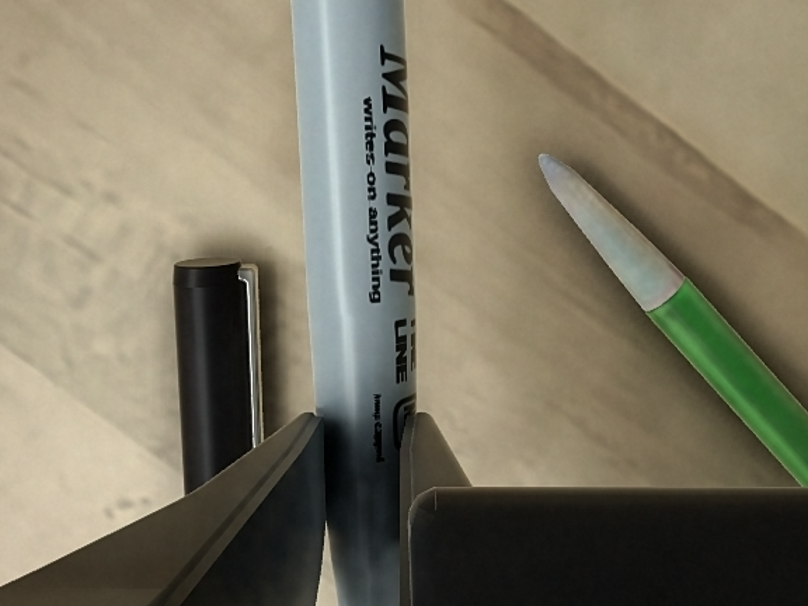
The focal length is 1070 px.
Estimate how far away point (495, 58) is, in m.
0.168
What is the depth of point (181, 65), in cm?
16.8
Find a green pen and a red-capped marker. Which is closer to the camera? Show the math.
Green pen: at (801, 431), depth: about 16.6 cm
Red-capped marker: at (358, 157), depth: about 12.3 cm
Depths: 12.3 < 16.6
Answer: red-capped marker
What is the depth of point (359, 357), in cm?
12.5
